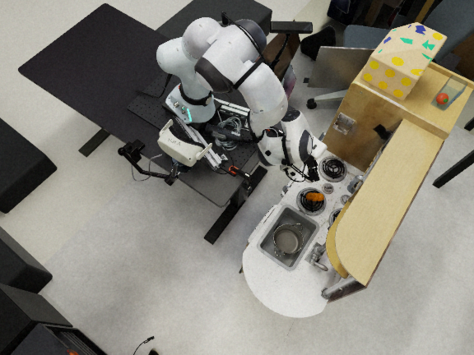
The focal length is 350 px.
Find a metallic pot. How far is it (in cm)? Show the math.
Pixel: (284, 242)
Edges: (287, 224), (289, 254)
Apparent size = sqrt((289 - 287)**2 + (254 - 224)**2) = 30 px
Real size ~ 13.2 cm
Depth = focal length * real size / apparent size = 350 * 13.2 / 30 = 154.0 cm
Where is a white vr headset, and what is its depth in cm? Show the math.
Pixel: (184, 147)
Edges: (160, 131), (203, 156)
Apparent size = sqrt((203 - 160)**2 + (156 - 131)**2) = 50 px
Real size ~ 20.2 cm
Depth = focal length * real size / apparent size = 350 * 20.2 / 50 = 141.4 cm
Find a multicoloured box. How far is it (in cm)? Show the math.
Pixel: (388, 67)
Edges: (381, 41), (423, 71)
Apparent size = sqrt((423 - 381)**2 + (71 - 41)**2) = 52 px
Real size ~ 18.6 cm
Depth = focal length * real size / apparent size = 350 * 18.6 / 52 = 125.2 cm
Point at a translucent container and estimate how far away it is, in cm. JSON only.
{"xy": [448, 91], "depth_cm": 118.8}
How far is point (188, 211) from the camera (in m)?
2.125
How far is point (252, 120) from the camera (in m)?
1.030
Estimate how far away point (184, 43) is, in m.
1.013
